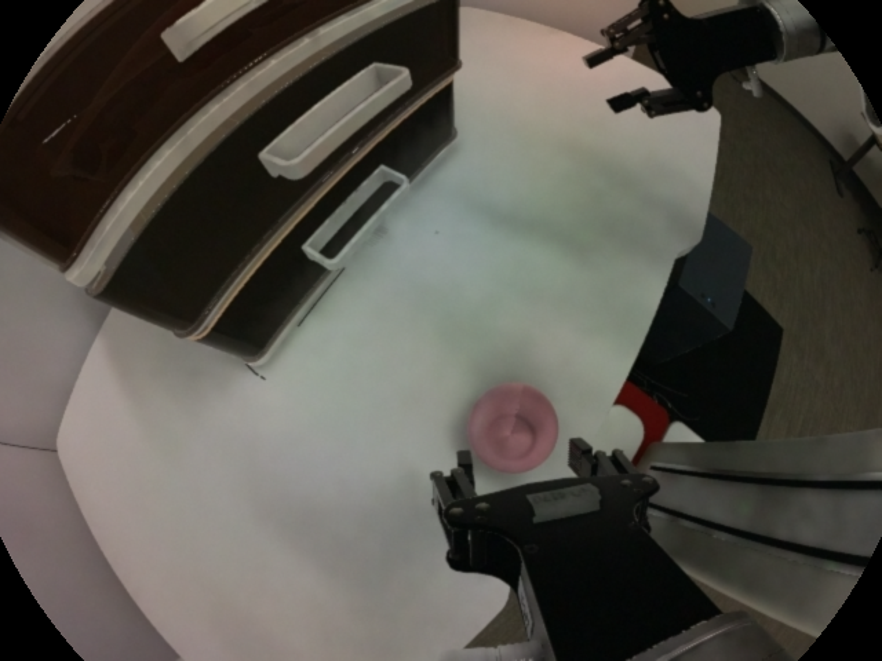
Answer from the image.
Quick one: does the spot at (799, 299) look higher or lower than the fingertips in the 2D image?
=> higher
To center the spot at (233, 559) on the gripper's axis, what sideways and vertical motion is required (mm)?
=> 248 mm left, 149 mm down
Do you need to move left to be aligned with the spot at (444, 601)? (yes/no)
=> yes
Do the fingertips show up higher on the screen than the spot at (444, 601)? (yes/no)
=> yes
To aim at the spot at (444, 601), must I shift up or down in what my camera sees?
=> down
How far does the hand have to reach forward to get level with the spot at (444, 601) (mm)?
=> 30 mm
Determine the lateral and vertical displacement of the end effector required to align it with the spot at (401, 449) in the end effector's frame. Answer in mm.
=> 78 mm left, 23 mm down
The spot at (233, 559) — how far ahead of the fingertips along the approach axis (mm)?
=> 43 mm
